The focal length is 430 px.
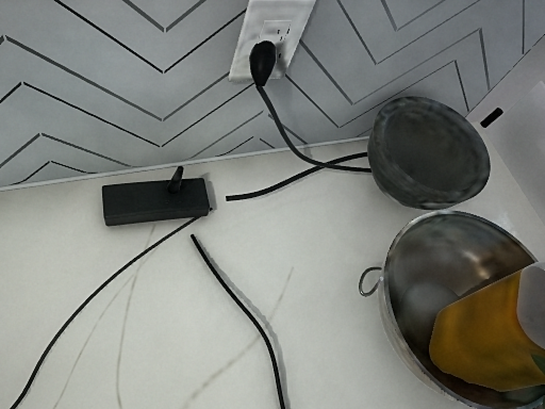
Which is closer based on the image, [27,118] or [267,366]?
[27,118]

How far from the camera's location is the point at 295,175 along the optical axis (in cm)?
72.9

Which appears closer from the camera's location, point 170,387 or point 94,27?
point 94,27

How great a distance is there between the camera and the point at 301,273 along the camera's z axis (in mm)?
646

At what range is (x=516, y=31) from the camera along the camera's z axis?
66.1 centimetres

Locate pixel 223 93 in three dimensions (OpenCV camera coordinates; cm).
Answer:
(-6.6, -14.8, 57.2)

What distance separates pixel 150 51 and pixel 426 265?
0.510 meters

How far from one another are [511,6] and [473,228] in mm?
320

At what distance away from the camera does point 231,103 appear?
59.8 cm

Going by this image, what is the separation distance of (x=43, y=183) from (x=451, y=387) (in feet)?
2.092

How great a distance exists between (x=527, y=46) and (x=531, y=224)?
0.319 metres

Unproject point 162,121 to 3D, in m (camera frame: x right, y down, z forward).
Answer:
(-0.150, -0.112, 0.585)

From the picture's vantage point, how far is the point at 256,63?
1.626 feet

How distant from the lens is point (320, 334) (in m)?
0.608

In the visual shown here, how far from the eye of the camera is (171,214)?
619 millimetres

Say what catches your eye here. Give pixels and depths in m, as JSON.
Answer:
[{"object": "dark grey bowl", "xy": [418, 161], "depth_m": 0.738}, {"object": "black box", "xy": [195, 199], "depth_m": 0.625}]

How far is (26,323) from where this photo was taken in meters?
0.527

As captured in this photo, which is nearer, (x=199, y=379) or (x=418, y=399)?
(x=199, y=379)
